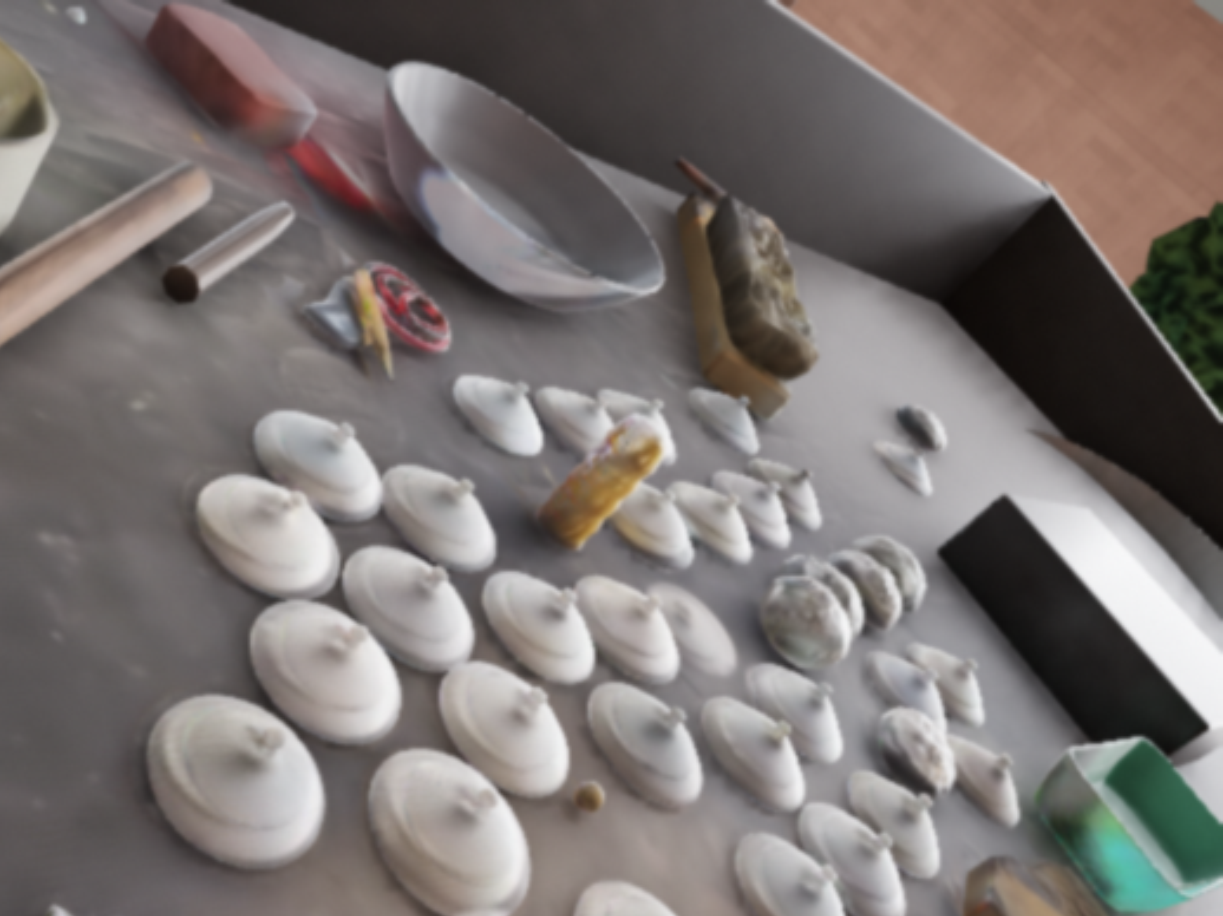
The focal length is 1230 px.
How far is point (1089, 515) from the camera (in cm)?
49.6
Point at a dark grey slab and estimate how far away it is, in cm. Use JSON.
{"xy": [1028, 570], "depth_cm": 43.4}
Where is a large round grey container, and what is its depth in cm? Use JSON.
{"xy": [492, 190], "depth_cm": 43.8}
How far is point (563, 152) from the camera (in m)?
0.447
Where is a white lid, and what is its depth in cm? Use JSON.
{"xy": [480, 404], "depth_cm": 31.3}
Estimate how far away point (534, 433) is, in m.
0.320
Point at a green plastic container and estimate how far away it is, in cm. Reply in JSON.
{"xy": [1127, 818], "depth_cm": 38.3}
